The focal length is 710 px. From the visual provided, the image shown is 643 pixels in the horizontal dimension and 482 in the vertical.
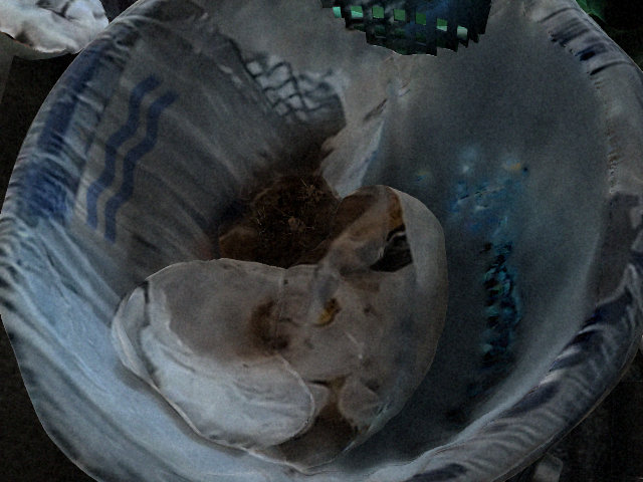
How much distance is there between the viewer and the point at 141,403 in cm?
30.5

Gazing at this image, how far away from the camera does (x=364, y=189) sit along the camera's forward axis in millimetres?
398

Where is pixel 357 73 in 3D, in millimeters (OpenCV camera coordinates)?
(19, -91, 388)

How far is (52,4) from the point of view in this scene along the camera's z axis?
0.36 metres

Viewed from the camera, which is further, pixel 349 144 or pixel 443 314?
pixel 349 144

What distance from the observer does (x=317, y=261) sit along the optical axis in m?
0.38

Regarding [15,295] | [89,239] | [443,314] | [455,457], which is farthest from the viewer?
[443,314]

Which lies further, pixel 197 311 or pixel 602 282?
pixel 197 311

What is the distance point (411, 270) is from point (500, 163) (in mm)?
73

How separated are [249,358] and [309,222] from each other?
8.8cm

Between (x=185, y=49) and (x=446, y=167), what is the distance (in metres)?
0.16

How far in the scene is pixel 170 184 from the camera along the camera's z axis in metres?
0.39

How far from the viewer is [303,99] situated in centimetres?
40.7

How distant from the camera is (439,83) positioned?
0.37 meters

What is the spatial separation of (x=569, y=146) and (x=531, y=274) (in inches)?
3.43

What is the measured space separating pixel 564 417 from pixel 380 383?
0.428 feet

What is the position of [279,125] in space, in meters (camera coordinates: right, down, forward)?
(-0.024, -0.067, 0.414)

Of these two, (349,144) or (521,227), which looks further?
(349,144)

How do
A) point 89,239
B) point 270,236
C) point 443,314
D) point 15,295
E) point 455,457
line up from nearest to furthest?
point 455,457
point 15,295
point 89,239
point 443,314
point 270,236

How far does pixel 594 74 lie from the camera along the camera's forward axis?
0.27 metres

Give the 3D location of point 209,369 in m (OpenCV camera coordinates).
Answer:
(-0.055, 0.063, 0.350)

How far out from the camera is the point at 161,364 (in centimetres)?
34.2

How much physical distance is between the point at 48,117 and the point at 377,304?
0.18 meters
